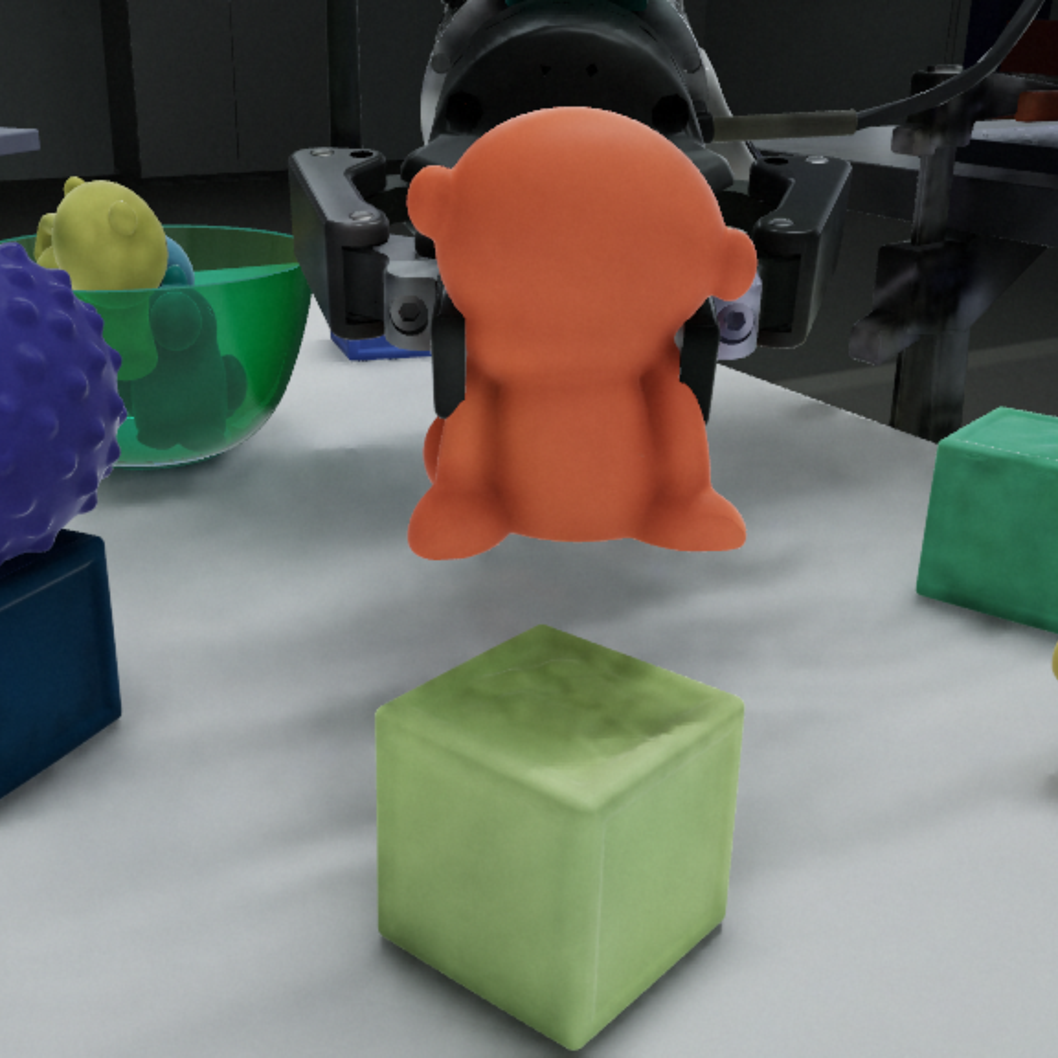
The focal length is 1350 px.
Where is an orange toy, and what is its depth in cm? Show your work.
Location: (605, 280)
Edges: (582, 106), (582, 541)
Span in pixels = 541 - 106 = 435 px
Actual span ~ 8.1 cm
Depth = focal length * actual span / span in pixels = 1350 * 8.1 / 435 = 25.1 cm
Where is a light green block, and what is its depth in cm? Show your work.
Location: (550, 737)
Edges: (531, 1026), (567, 632)
Span in pixels = sqrt((567 - 531)**2 + (1026 - 632)**2) = 396 px
Actual span ~ 8.2 cm
Depth = focal length * actual span / span in pixels = 1350 * 8.2 / 396 = 28.0 cm
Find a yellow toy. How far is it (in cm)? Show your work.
Location: (98, 232)
Edges: (96, 290), (111, 181)
Span in pixels = sqrt((111 - 96)**2 + (290 - 181)**2) = 110 px
Actual span ~ 4.1 cm
Depth = focal length * actual span / span in pixels = 1350 * 4.1 / 110 = 50.3 cm
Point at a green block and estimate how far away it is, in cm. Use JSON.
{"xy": [1029, 476], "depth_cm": 42.0}
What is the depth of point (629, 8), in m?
0.386
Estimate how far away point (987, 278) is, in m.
0.667
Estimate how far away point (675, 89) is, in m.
0.351
